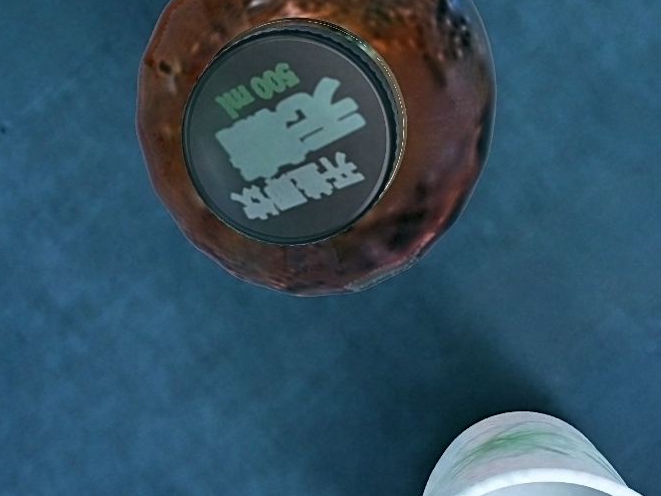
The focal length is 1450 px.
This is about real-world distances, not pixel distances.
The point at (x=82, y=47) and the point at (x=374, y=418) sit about 13 centimeters from each other.
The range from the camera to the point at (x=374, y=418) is 41 centimeters.
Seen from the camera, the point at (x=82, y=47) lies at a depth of 40 centimeters.
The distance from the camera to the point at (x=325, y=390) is 41 centimeters.
